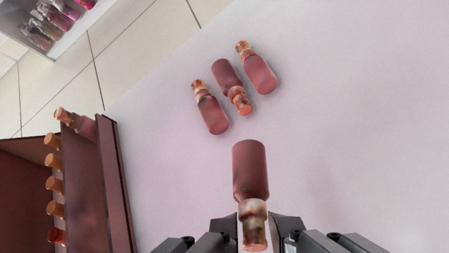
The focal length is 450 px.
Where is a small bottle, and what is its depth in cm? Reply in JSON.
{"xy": [255, 240], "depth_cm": 21.2}
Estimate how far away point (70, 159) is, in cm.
41.2
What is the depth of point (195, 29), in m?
1.73
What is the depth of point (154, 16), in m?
1.94
